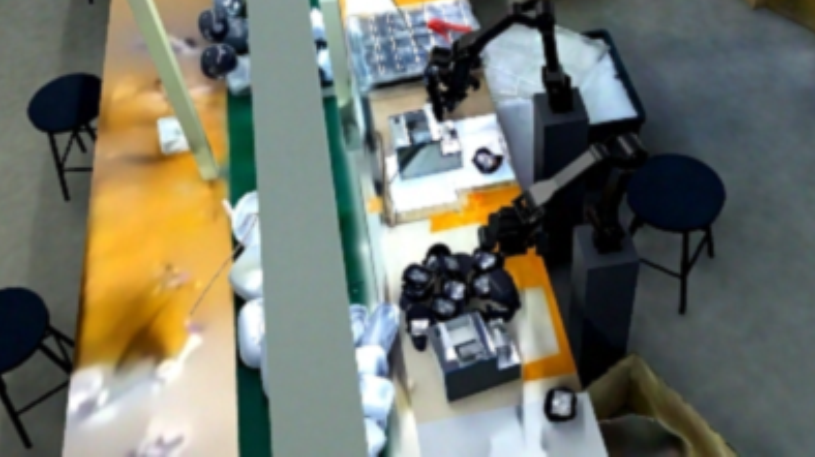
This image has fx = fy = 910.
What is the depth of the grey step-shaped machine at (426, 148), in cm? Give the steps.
Actual size ≈ 18.8 cm
Endpoints: (418, 110), (432, 173)
Size in pixels = √((432 - 418)² + (173 - 110)²) = 65 px
Depth = focal length × actual size / size in pixels = 910 × 18.8 / 65 = 263.2 cm
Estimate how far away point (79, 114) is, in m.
3.446
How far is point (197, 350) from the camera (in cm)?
234.7
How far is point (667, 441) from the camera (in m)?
2.563
